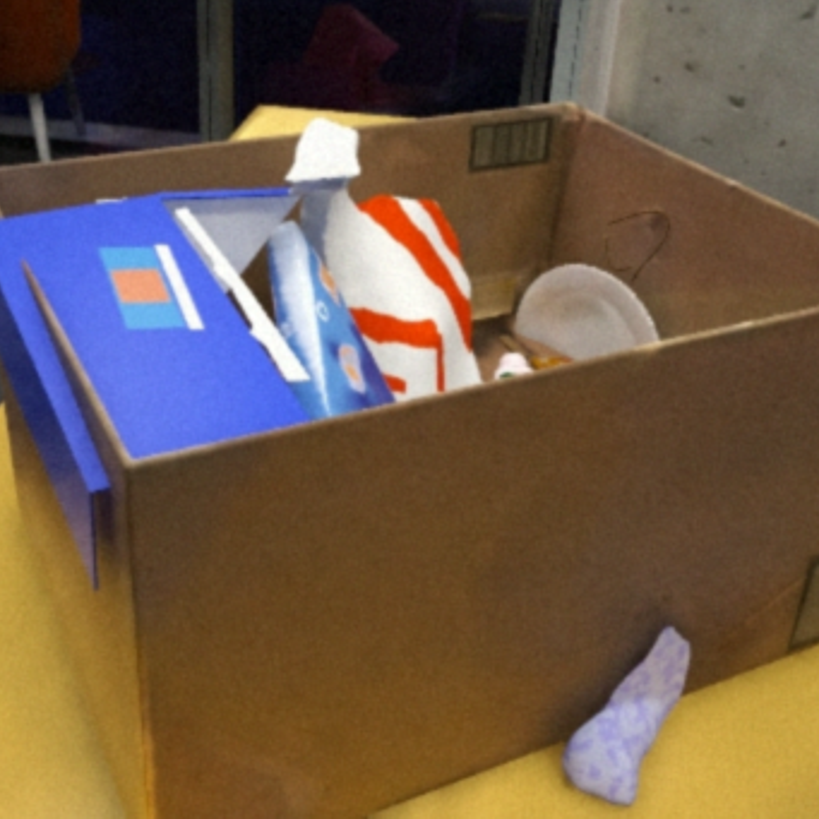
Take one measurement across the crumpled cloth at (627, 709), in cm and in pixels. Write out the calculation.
True span ≈ 10.1 cm
Edges: (591, 794), (663, 629)
Apparent span = √((663 − 591)² + (794 − 629)²) = 180 px
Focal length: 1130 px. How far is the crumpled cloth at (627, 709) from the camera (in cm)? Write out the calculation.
Depth = focal length × true span / apparent span = 1130 × 10.1 / 180 = 63.4 cm
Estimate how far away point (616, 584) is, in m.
0.63
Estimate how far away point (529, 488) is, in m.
0.56
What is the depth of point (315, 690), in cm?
56.0
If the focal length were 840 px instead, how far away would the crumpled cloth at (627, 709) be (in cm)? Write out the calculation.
Depth = focal length × true span / apparent span = 840 × 10.1 / 180 = 47.1 cm
